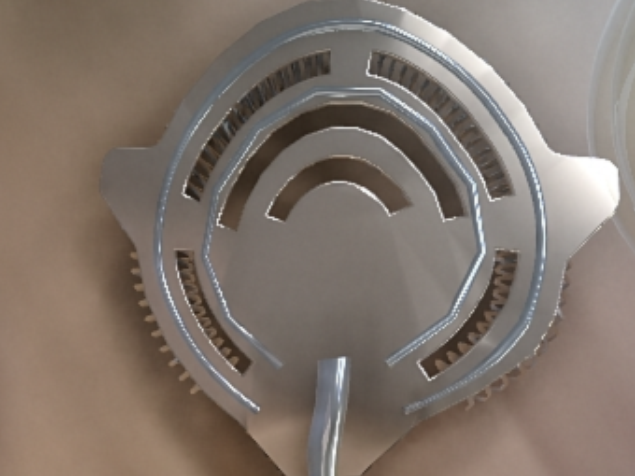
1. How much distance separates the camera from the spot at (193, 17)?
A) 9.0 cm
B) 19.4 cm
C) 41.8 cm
B
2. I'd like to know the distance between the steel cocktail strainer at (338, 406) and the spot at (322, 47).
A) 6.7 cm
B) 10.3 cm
A
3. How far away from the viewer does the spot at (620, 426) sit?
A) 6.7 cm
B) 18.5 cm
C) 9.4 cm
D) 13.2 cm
B
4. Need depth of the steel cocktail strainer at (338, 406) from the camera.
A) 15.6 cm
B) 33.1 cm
A
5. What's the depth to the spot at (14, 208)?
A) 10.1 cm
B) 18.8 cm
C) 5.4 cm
B
